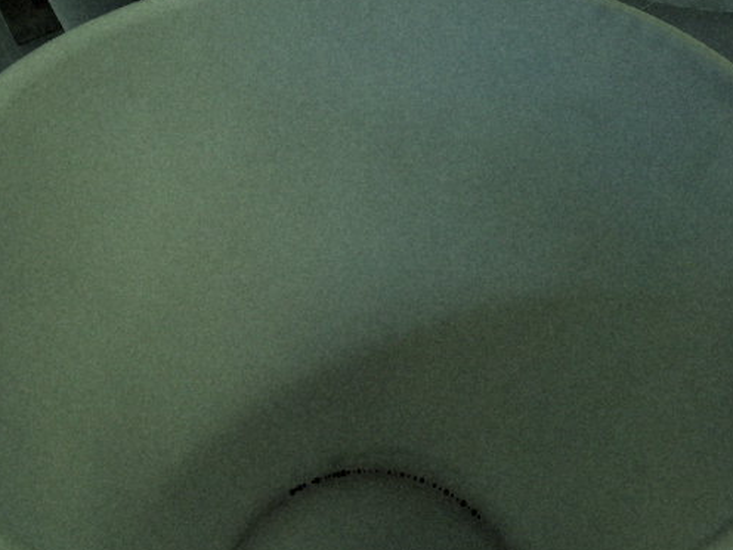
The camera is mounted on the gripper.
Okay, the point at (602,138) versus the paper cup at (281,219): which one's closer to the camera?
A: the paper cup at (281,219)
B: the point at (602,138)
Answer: B
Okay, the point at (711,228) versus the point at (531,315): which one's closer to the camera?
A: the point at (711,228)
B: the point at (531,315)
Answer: A
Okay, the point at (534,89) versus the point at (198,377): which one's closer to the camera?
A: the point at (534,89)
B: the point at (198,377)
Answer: A
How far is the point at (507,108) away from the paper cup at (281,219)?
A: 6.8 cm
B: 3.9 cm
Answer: B
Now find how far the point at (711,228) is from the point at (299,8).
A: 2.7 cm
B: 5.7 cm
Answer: B
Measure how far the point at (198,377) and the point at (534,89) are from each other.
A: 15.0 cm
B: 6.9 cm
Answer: B
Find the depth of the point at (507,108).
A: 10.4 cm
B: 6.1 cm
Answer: A
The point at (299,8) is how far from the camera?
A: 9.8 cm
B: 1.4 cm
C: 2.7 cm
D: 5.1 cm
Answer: A
